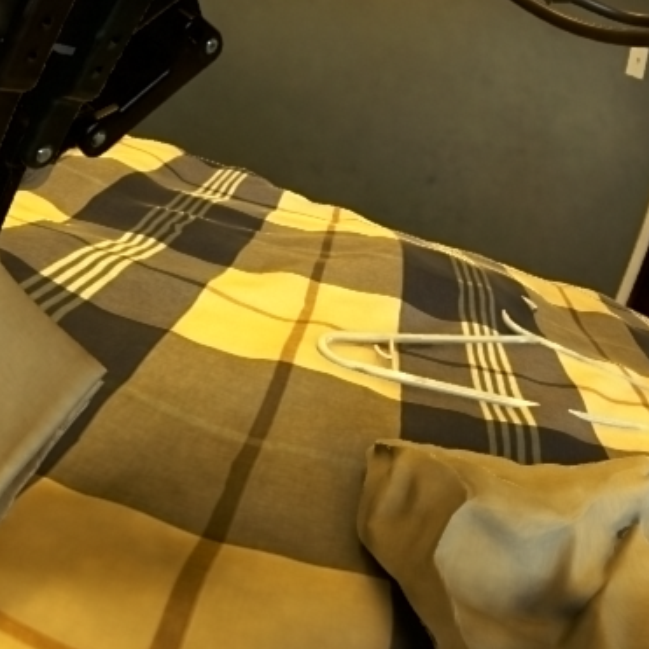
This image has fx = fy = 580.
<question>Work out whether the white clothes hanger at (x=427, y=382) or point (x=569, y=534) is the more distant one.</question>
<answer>white clothes hanger at (x=427, y=382)</answer>
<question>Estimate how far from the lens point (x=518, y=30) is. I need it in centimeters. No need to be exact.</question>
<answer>163</answer>
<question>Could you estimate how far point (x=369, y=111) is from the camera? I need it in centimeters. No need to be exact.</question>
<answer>178</answer>
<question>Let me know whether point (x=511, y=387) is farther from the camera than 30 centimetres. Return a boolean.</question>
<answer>True</answer>
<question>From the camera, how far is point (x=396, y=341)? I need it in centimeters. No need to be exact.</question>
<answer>44</answer>
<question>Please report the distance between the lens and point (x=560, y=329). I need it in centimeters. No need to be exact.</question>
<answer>59</answer>
